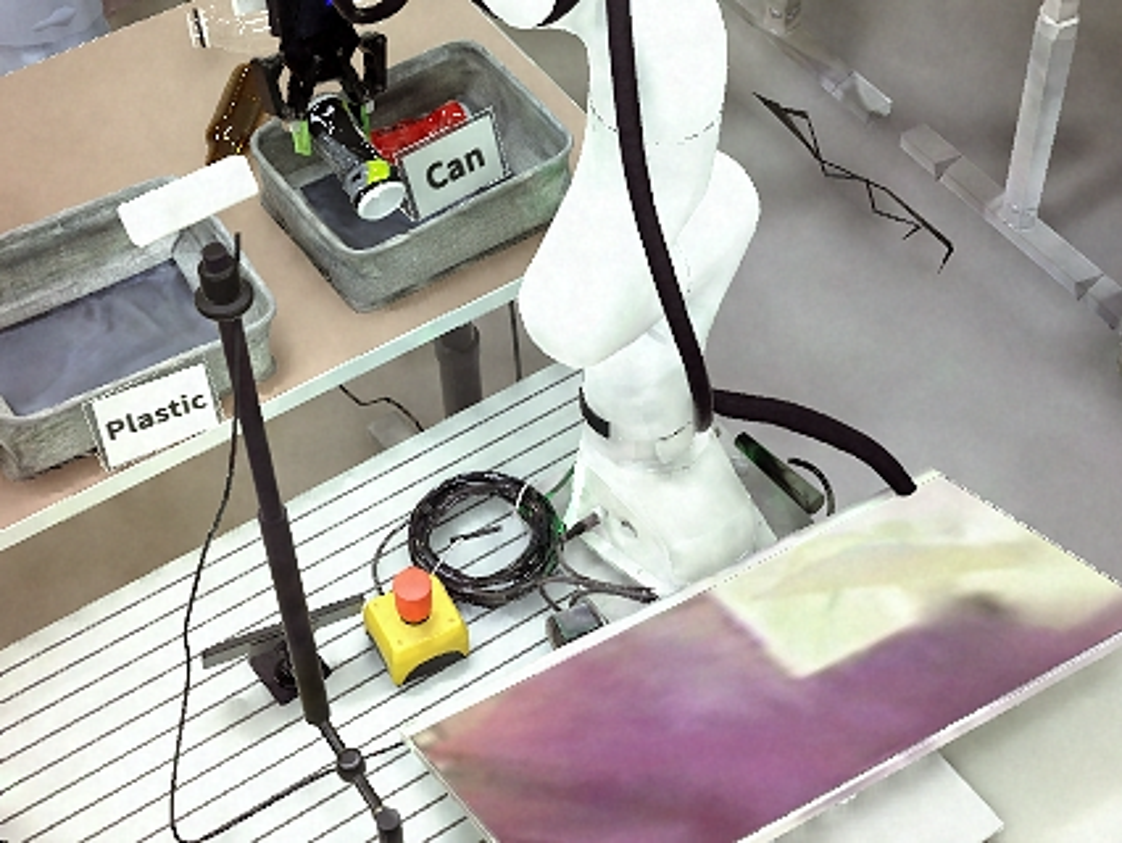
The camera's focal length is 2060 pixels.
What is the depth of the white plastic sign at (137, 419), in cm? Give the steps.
Physical size ≈ 12.1 cm
Endpoints: (95, 438), (214, 387)
Size in pixels = √((214 - 95)² + (438 - 387)²) = 129 px
Distance = focal length · physical size / size in pixels = 2060 · 12.1 / 129 = 193.2 cm
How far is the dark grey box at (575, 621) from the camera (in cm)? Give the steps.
Physical size ≈ 5.3 cm
Endpoints: (548, 635), (597, 610)
Size in pixels = √((597 - 548)² + (635 - 610)²) = 55 px
Distance = focal length · physical size / size in pixels = 2060 · 5.3 / 55 = 198.5 cm
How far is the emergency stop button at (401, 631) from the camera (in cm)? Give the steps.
Physical size ≈ 8.8 cm
Endpoints: (374, 648), (452, 603)
Size in pixels = √((452 - 374)² + (648 - 603)²) = 90 px
Distance = focal length · physical size / size in pixels = 2060 · 8.8 / 90 = 201.4 cm
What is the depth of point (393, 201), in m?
2.06
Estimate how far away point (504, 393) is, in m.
2.21
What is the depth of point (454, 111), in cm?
219.4
